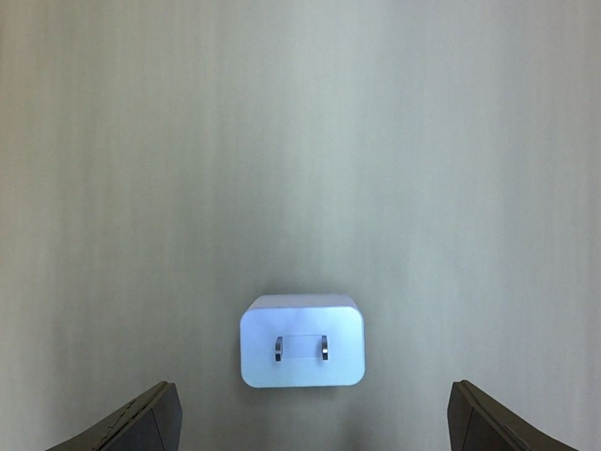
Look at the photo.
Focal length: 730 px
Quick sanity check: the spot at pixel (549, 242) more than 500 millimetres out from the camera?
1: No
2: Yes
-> 1
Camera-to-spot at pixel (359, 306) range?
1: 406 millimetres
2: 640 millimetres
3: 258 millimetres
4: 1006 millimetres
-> 3
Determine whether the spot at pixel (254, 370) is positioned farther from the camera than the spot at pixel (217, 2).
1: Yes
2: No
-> 2
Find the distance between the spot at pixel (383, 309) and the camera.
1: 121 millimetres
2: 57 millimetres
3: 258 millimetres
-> 3
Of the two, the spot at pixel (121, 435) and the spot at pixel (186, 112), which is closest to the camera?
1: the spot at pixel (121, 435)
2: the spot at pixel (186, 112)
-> 1
